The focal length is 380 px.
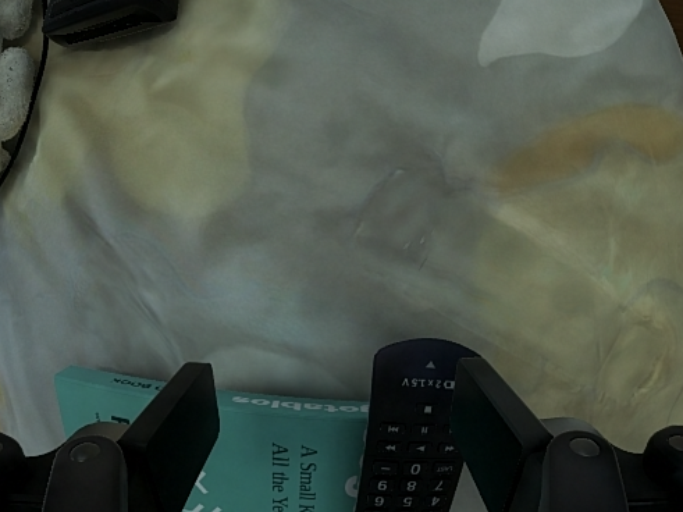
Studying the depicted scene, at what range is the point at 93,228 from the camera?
0.185m

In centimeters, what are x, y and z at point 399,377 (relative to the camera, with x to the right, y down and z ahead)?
(2.5, 5.1, 15.1)

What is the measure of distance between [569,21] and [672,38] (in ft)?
0.322

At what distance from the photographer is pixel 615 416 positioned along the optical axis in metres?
0.191

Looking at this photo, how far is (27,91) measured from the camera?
0.179 meters

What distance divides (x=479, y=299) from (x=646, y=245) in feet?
0.389

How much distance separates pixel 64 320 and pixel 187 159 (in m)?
0.145

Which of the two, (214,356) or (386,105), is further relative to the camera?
(214,356)

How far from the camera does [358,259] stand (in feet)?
0.608

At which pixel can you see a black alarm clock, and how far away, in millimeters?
[116,10], 159 millimeters

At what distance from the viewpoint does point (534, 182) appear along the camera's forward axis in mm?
178

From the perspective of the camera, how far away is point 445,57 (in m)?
0.176

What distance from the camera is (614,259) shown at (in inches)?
7.13

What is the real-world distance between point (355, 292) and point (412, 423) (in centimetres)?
6.9

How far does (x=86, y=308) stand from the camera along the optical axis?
0.198 metres

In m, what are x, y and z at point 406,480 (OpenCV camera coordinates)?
(0.031, 0.104, 0.152)

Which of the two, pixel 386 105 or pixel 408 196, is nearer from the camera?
pixel 386 105
